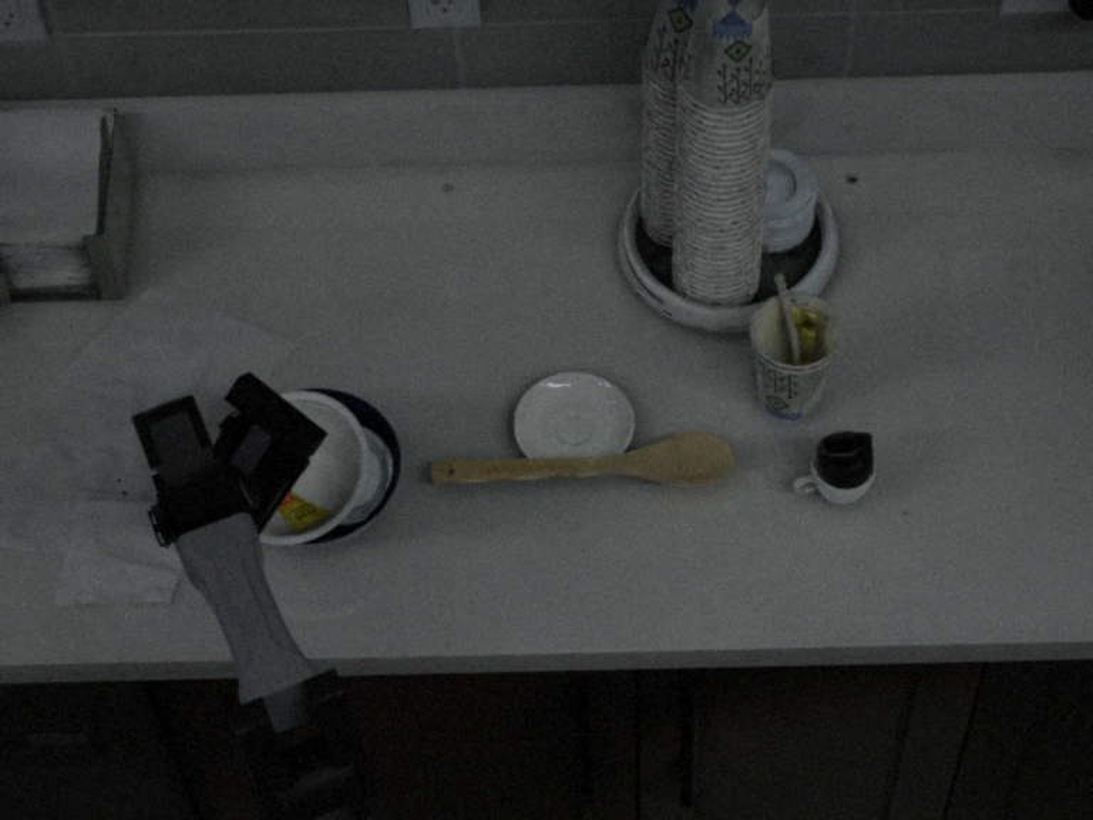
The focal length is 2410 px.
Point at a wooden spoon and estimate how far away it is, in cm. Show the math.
Location: (662, 466)
Edges: (492, 459), (734, 459)
Apparent span = 734 - 492 = 242 px
Physical span ≈ 23.9 cm
Depth = focal length * physical span / apparent span = 2410 * 23.9 / 242 = 238.0 cm
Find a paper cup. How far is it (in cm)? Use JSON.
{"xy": [801, 386], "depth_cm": 236.0}
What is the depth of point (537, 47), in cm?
248.9
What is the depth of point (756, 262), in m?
2.451
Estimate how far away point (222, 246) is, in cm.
257.1
